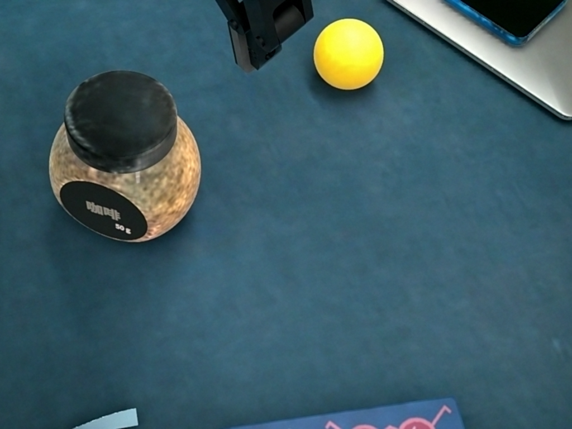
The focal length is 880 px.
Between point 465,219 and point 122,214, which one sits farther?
point 465,219

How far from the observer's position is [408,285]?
22.65 inches

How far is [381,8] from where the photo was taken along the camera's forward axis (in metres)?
0.706

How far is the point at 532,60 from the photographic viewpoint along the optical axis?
26.61 inches

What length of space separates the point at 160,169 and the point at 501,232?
24.3 cm

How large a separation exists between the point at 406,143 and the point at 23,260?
0.913 feet

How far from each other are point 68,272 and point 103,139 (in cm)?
10.6

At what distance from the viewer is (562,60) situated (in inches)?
26.72

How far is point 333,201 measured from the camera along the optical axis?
1.981 feet

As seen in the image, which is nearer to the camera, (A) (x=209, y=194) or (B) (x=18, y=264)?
(B) (x=18, y=264)

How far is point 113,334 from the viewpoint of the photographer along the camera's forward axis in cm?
53.7

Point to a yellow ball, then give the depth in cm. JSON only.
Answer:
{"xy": [338, 44], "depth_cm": 61.8}

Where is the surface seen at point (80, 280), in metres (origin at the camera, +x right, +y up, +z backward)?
(-0.130, -0.041, -0.554)

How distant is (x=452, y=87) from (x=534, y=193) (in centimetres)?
10.6

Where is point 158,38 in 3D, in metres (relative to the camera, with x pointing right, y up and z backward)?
(-0.096, 0.133, -0.665)

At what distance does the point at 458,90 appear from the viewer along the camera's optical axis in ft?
2.193

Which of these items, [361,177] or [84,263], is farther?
[361,177]

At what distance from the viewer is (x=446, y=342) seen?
21.91 inches
